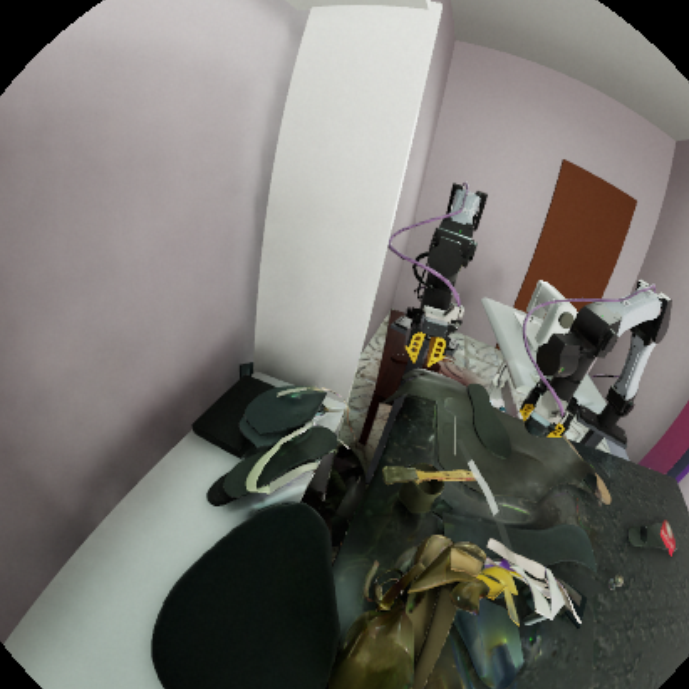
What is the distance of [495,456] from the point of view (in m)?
0.54

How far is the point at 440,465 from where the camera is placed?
1.685ft

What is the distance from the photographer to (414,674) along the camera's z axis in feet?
0.64

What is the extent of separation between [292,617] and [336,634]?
2.34 inches

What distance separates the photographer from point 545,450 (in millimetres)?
572

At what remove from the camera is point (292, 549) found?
29.2cm

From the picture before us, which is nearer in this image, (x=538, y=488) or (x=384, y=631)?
(x=384, y=631)

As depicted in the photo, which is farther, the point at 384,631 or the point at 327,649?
the point at 384,631

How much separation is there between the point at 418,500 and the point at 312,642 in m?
0.25

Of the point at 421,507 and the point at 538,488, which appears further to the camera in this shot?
the point at 538,488

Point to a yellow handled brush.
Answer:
(389, 475)

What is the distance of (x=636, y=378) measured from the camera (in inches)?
20.43

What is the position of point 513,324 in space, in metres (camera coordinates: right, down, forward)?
(0.947, -0.127, 1.535)

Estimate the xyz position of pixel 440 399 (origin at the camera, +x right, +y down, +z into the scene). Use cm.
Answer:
(22.2, 12.6, 67.6)

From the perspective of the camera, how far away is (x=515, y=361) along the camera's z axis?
3.683 feet

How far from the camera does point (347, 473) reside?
29.56 inches

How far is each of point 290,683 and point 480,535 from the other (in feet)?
1.16

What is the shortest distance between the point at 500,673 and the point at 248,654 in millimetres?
317
